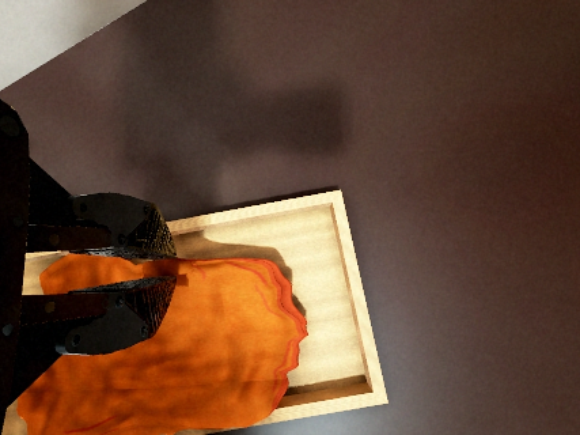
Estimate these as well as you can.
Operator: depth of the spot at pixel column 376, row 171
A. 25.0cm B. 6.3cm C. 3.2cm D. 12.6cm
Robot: A
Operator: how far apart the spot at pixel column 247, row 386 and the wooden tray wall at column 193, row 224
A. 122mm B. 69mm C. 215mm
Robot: A
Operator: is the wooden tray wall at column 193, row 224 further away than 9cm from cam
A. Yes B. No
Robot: A
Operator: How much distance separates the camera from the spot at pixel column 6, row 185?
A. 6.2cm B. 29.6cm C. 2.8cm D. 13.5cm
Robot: A
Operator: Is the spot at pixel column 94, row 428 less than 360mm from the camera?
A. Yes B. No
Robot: A
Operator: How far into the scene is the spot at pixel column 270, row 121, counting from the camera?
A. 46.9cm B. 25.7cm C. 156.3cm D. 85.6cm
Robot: B
